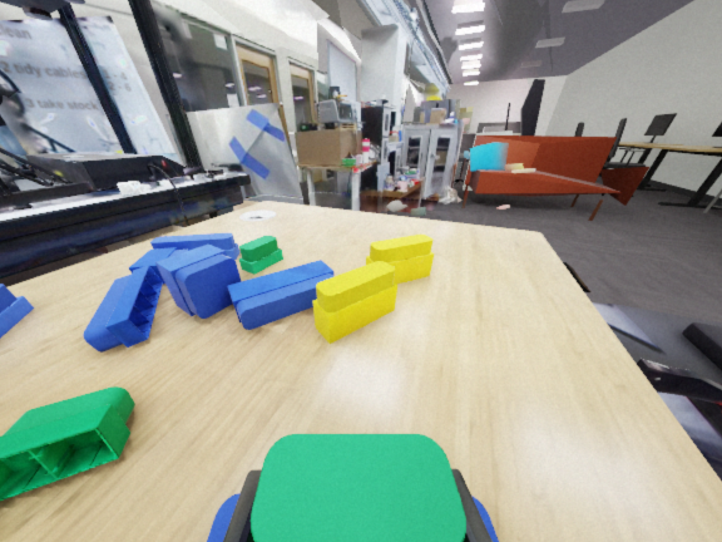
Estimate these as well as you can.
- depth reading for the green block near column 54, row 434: 12.1 cm
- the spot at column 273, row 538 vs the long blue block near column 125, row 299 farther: The long blue block near column 125, row 299
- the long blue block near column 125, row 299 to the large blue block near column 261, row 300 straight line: 14.9 cm
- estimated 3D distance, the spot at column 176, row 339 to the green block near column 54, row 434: 11.4 cm
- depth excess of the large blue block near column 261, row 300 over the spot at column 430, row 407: 6.3 cm
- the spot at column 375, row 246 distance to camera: 31.2 cm
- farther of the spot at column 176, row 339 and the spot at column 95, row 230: The spot at column 95, row 230
